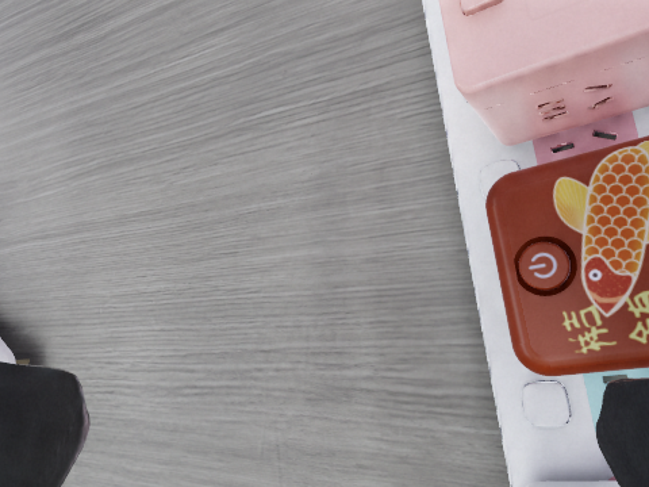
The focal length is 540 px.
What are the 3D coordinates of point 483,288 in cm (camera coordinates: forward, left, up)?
(20.6, -6.1, -1.7)

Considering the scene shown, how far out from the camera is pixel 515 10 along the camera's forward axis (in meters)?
0.152

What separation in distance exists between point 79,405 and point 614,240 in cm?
12.4

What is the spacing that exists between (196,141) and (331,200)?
0.353ft

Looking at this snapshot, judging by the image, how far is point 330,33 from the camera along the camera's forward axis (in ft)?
0.965

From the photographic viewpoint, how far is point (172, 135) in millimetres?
347

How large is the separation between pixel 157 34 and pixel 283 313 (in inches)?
8.46

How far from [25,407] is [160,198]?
0.950 ft

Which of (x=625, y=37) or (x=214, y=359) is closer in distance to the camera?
(x=625, y=37)

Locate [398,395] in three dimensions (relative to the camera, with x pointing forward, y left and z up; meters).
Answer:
(0.250, -0.034, -0.071)

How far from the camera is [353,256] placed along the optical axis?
0.271 metres

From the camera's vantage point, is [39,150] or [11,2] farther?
[11,2]

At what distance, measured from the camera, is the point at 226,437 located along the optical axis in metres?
0.297

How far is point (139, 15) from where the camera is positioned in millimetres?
378

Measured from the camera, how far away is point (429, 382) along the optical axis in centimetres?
24.3

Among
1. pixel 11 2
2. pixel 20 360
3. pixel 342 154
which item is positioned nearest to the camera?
pixel 342 154

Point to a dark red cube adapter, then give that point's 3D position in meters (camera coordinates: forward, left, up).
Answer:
(617, 259), at (0.132, -0.073, -0.004)

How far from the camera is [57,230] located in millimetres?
396
